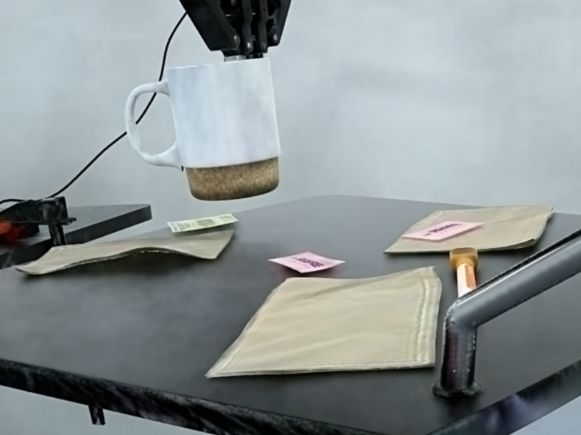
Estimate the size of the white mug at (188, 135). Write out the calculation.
True size ≈ 12.7 cm
Opposite edges: (130, 142), (276, 125)
Size in the image = √((276 − 130)² + (142 − 125)²) = 147 px
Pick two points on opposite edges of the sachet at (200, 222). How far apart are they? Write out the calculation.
True size ≈ 6.2 cm
Opposite edges: (170, 227), (235, 218)
Size in the image = √((235 − 170)² + (227 − 218)²) = 66 px
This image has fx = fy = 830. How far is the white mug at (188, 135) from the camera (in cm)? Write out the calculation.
Distance = focal length × true size ÷ size in the image = 830 × 12.7 ÷ 147 = 71.7 cm
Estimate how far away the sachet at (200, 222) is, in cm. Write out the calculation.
Distance = focal length × true size ÷ size in the image = 830 × 6.2 ÷ 66 = 78.0 cm
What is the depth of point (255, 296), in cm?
53.0
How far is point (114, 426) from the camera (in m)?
1.94
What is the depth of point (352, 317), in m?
0.46
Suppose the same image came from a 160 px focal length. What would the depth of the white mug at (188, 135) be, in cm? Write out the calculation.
Distance = focal length × true size ÷ size in the image = 160 × 12.7 ÷ 147 = 13.8 cm
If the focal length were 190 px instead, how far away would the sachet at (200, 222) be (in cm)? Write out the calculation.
Distance = focal length × true size ÷ size in the image = 190 × 6.2 ÷ 66 = 17.8 cm
